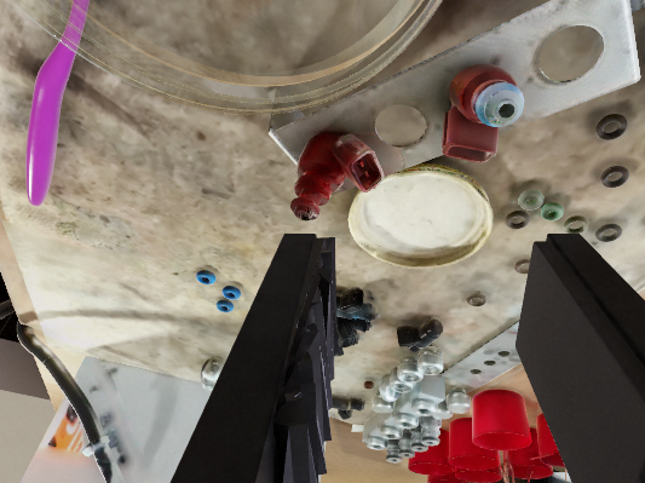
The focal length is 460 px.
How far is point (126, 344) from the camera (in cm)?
44.5
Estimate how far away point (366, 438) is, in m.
0.532
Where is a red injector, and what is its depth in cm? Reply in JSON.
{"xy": [499, 99], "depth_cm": 13.2}
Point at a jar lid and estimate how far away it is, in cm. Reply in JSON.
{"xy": [425, 228], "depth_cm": 27.7}
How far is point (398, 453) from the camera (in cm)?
50.9
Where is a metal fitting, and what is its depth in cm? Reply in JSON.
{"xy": [432, 426], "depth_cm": 46.9}
